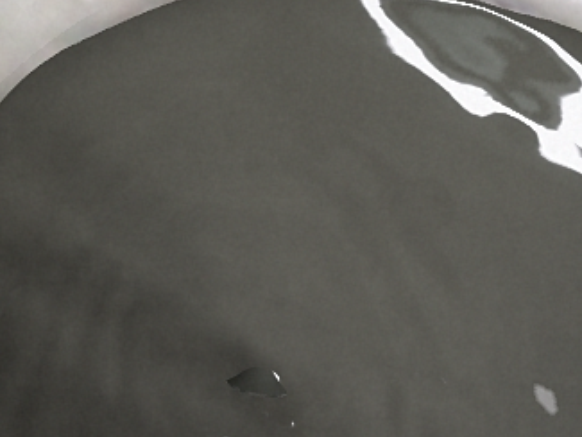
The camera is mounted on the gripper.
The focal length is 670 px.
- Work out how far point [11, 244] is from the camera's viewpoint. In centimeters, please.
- Around 14.0 cm
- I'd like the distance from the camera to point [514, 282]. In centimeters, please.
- Around 14.2 cm
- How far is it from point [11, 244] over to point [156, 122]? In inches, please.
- Around 1.6 in
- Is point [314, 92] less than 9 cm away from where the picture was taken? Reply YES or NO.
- NO
